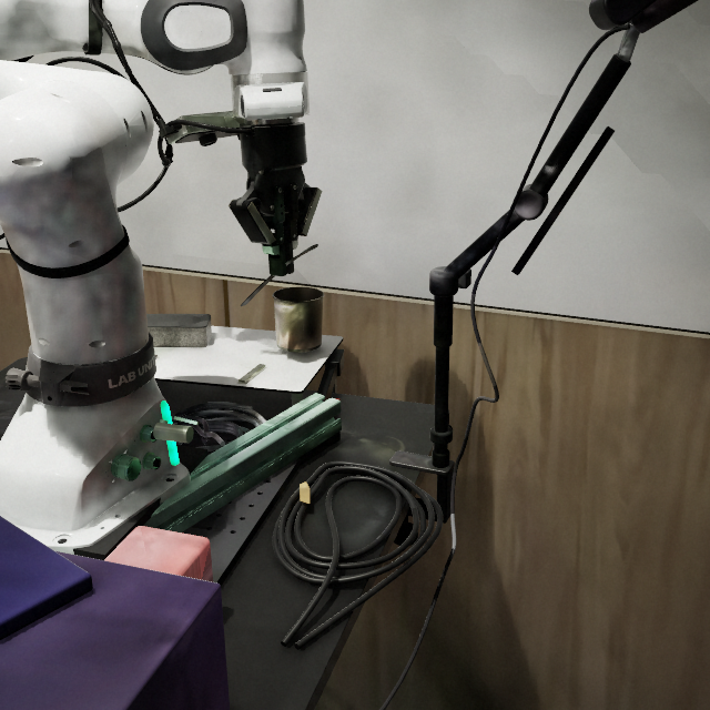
[INFO] nearest to cam (the metal container at (293, 324)|the surface at (391, 663)): the metal container at (293, 324)
[INFO] camera distance the surface at (578, 553) minus the dark grey eraser at (178, 336): 1.2 feet
[INFO] estimated 3D distance, the dark grey eraser at (178, 336) to the black cable coil at (304, 495): 1.2 feet
[INFO] front-most of the surface at (8, 214), the black cable coil at (304, 495): the surface at (8, 214)
[INFO] the surface at (363, 327) range from camera: 5.5 feet
[INFO] lens-to-surface at (460, 170) distance: 5.0 feet
